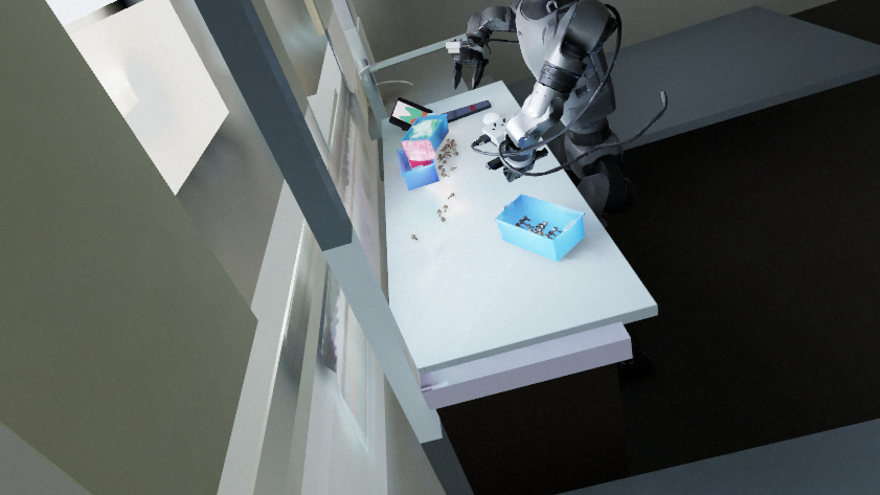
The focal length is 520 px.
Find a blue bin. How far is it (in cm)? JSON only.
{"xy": [558, 245], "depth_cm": 92.9}
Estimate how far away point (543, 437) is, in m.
1.048
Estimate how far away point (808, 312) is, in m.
1.533
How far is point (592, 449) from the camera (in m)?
1.085
